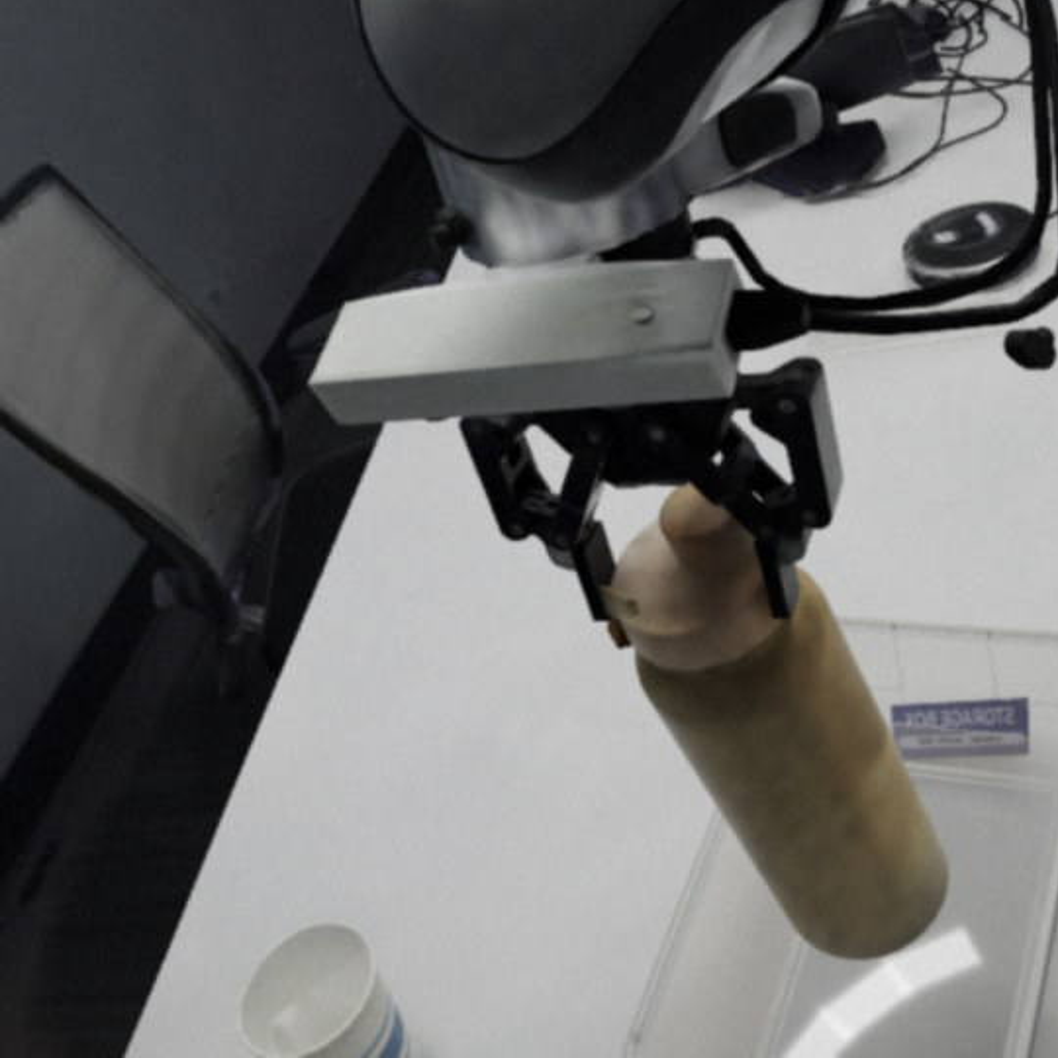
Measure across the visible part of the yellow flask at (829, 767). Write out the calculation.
Actual span ≈ 8.5 cm
Opposite edges: (727, 822), (891, 734)
Span in pixels = √((891 − 727)² + (822 − 734)²) = 186 px
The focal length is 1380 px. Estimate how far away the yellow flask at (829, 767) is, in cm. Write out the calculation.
Distance from the camera = focal length × actual span ÷ span in pixels = 1380 × 8.5 ÷ 186 = 63.1 cm
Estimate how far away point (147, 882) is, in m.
2.08
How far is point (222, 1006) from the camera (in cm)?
95.8
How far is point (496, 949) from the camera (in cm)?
92.8
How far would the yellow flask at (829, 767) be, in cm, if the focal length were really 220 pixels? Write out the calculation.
Distance from the camera = focal length × actual span ÷ span in pixels = 220 × 8.5 ÷ 186 = 10.1 cm
